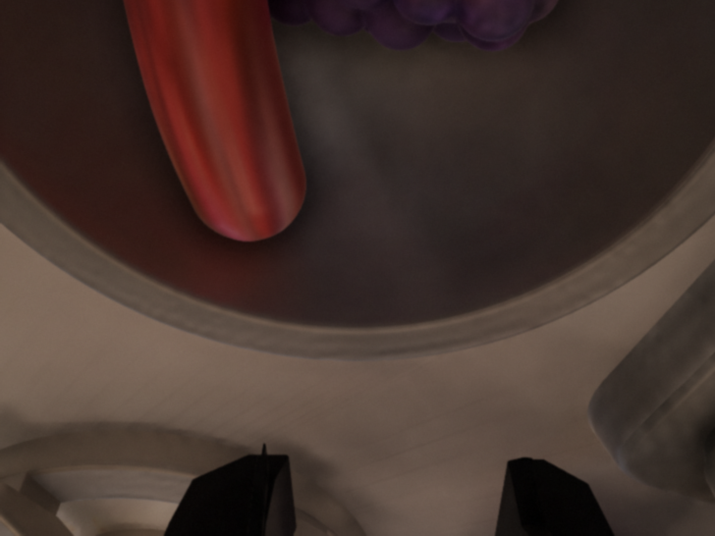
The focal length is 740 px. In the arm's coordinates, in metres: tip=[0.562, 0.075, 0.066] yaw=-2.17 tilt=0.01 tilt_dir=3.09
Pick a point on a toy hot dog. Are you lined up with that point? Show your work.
Toy hot dog: at (239, 134)
Spot straight below the gripper: (387, 256)
Error right in the picture: about -0.029 m
Error up in the picture: about 0.039 m
Picture right, in the arm's axes = (cos(yaw), sin(yaw)) = (cos(-2.17), sin(-2.17)) = (-0.564, -0.826)
Picture up, in the arm's axes = (-sin(yaw), cos(yaw)) = (0.826, -0.564)
Move = error right * picture right + error up * picture up = -0.029 * (-0.564, -0.826) + 0.039 * (0.826, -0.564) = (0.049, 0.002) m
Target = tip + move = (0.562, 0.075) + (0.049, 0.002) = (0.611, 0.077) m
Distance to move = sqrt(0.049^2 + 0.002^2) = 0.049 m
Lined up (within 0.02 m)? 0.049 >= 0.02, so no
